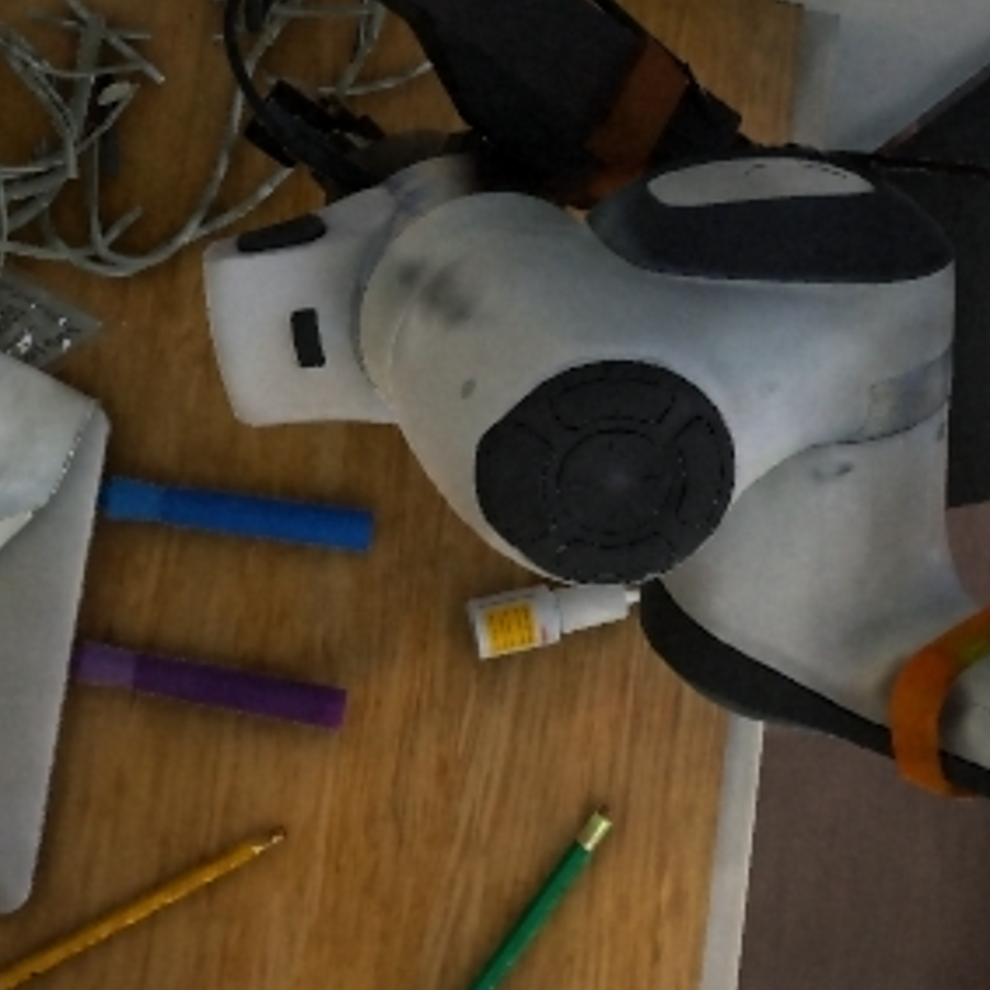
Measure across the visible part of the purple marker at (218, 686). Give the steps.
Physical size: about 9.3 cm
Edge pixels: (133, 670), (345, 710)
Apparent size = sqrt((345 - 133)^2 + (710 - 670)^2) = 216 px
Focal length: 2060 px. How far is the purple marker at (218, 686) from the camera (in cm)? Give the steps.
Depth = focal length * physical size / apparent size = 2060 * 9.3 / 216 = 88.7 cm
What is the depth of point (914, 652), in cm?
61.6
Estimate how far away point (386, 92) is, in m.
0.947
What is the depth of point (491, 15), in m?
0.699
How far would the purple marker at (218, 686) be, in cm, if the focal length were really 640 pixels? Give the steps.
Depth = focal length * physical size / apparent size = 640 * 9.3 / 216 = 27.6 cm
